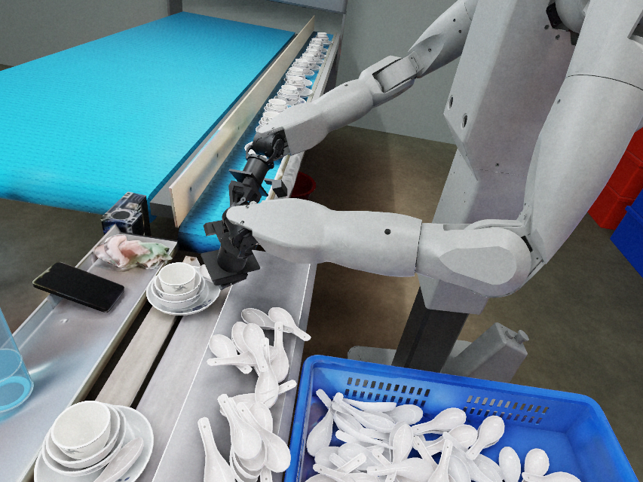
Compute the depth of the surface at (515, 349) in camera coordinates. Roughly 123.1 cm from the viewpoint.
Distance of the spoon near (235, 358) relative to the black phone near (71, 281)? Close to 39.8 cm.
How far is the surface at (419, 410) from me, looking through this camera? I'd estimate 82.3 cm.
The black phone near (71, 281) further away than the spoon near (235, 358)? Yes.
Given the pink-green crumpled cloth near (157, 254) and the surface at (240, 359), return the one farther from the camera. The pink-green crumpled cloth near (157, 254) lies farther out.
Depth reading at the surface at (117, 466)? Around 63.9 cm.
